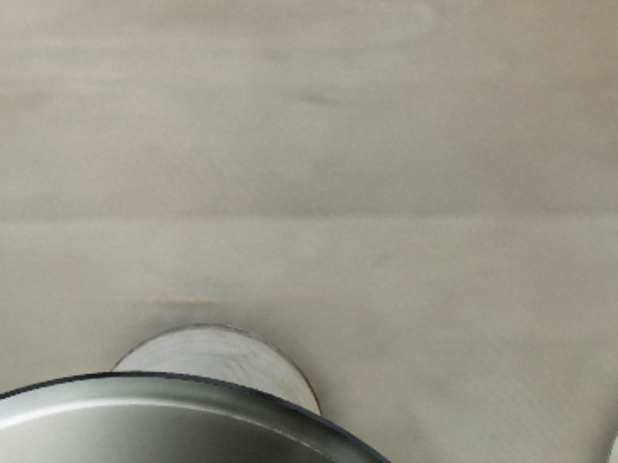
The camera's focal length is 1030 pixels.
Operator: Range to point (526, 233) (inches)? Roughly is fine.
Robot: Its depth is about 11 inches.
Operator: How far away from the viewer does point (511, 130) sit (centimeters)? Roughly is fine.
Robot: 28 centimeters.
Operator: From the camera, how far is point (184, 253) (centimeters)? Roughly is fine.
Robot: 27 centimeters or so.
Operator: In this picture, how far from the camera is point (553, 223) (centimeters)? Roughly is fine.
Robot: Maybe 28 centimeters.
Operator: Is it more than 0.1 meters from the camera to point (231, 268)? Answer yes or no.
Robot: Yes
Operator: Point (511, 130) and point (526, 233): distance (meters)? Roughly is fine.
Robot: Around 0.03 meters, point to point.
